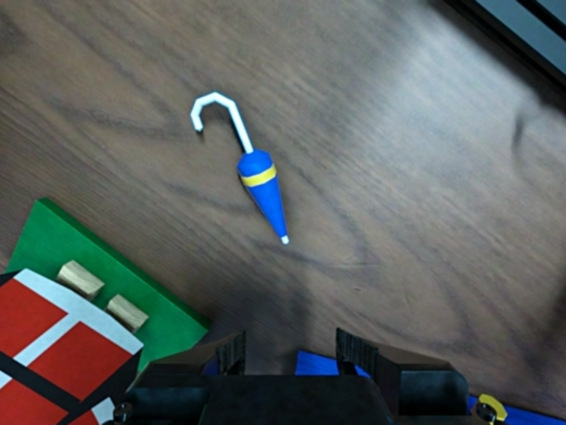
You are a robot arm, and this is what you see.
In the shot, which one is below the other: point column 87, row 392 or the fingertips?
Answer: Point column 87, row 392.
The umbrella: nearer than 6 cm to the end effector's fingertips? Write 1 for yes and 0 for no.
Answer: 0
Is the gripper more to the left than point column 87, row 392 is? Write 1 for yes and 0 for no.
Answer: 0
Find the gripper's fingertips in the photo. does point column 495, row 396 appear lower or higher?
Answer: Lower.
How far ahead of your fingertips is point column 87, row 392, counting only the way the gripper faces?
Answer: 3.6 cm.
